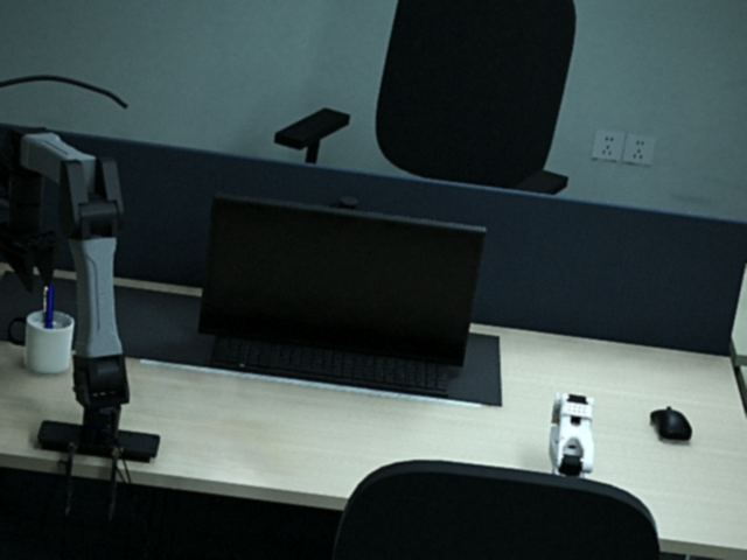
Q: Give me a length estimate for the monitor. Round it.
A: 0.5 metres
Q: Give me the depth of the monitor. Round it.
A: 4.5 metres
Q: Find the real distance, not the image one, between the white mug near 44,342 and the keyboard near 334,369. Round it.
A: 0.5 metres
